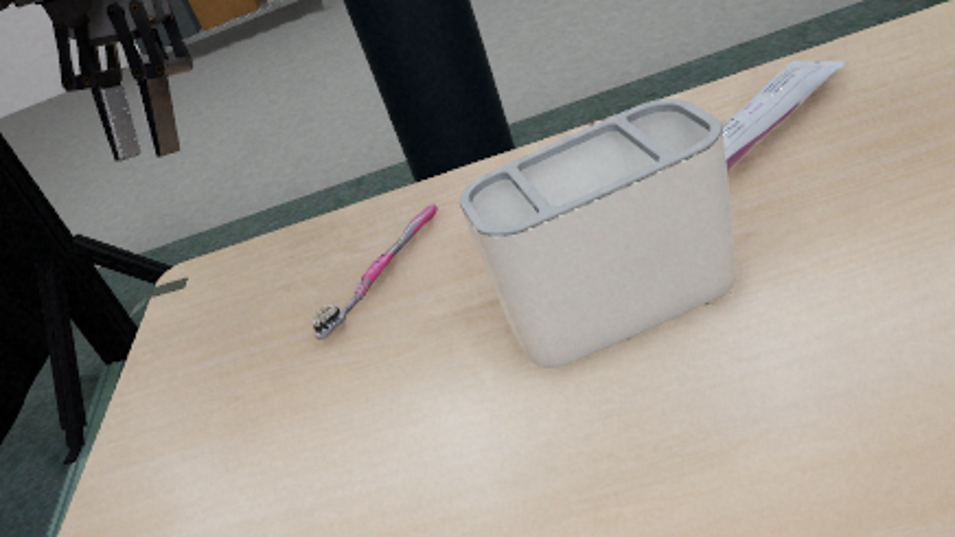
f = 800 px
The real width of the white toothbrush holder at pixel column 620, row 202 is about 15 centimeters.
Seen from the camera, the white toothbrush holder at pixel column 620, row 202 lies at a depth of 45 centimeters.
